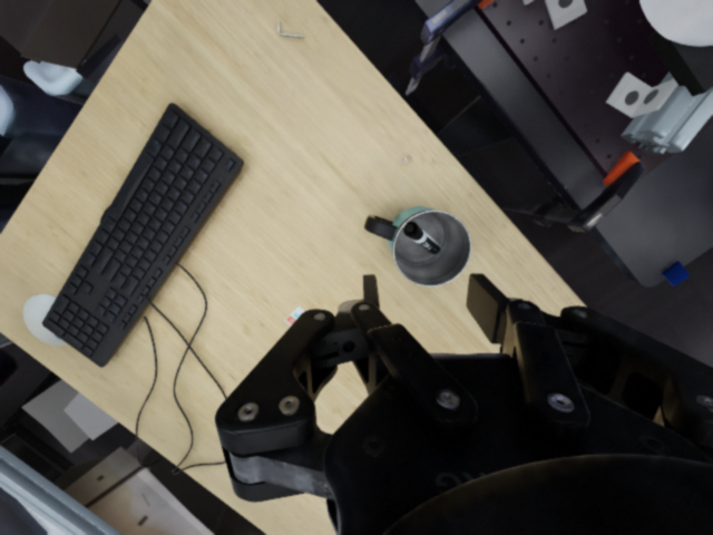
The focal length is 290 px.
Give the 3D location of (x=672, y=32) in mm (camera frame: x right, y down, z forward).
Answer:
(296, -220, 273)

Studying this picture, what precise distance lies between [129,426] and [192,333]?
250 mm

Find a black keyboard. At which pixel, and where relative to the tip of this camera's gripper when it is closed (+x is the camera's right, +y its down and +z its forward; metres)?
[135, 223], offset (-0.371, -0.078, 0.271)

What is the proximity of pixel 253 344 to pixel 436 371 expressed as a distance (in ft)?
1.589

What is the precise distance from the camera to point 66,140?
437mm

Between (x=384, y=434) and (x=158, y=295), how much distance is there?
0.543 metres

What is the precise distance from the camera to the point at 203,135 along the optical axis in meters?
0.406

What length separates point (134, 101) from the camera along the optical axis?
0.419 metres

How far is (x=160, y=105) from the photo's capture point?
0.418 m

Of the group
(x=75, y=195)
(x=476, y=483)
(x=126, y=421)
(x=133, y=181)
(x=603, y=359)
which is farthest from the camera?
(x=126, y=421)

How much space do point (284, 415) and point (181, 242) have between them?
1.482 feet

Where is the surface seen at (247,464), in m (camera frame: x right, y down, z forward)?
(-0.026, 0.048, 0.071)

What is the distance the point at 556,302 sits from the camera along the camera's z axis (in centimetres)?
46.0

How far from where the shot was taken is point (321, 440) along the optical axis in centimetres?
7.4

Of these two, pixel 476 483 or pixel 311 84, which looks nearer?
pixel 476 483

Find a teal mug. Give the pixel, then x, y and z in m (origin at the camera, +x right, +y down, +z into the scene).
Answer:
(439, 222), at (0.121, -0.066, 0.426)

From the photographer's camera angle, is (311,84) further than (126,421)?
No

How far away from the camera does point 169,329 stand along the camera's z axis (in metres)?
0.506

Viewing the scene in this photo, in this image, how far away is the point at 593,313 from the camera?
11.1 centimetres
